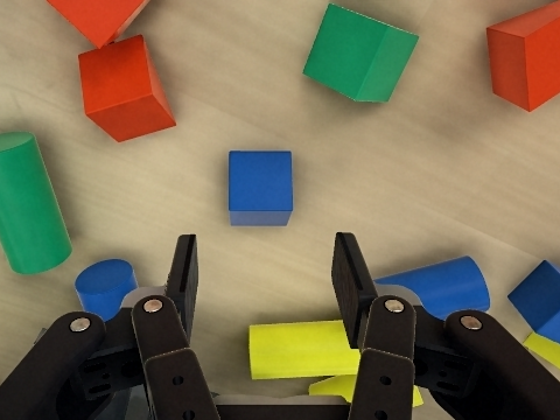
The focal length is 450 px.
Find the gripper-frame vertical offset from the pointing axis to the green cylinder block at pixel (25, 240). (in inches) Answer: Down by 0.6 in.
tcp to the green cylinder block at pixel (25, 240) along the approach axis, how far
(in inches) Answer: 1.1 in.
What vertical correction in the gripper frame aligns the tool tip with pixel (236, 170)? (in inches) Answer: Up by 0.4 in.
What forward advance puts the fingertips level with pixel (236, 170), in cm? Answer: 4.8 cm.
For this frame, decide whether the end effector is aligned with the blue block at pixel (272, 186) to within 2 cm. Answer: Yes.
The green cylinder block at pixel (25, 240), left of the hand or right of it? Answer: Left.
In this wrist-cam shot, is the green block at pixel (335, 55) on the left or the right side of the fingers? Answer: Right.
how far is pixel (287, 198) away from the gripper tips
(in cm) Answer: 4.1 cm.
